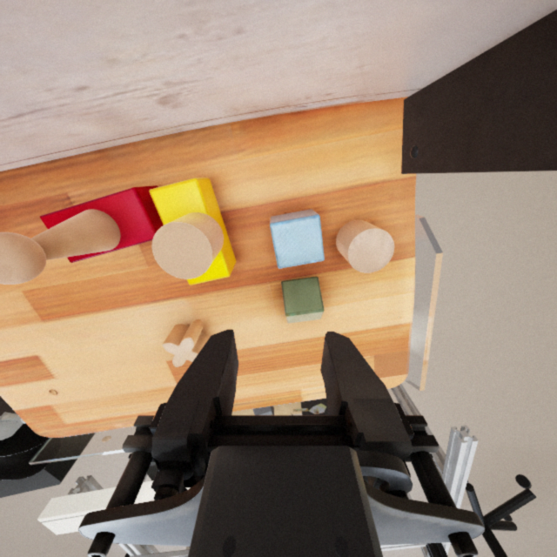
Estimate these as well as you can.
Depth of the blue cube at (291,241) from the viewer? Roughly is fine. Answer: 14 centimetres
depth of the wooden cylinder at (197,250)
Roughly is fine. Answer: 11 centimetres
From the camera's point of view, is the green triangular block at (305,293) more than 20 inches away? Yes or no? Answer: No
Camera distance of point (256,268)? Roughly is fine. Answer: 18 centimetres
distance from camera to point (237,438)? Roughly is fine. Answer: 7 centimetres
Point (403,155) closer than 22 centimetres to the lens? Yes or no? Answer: Yes
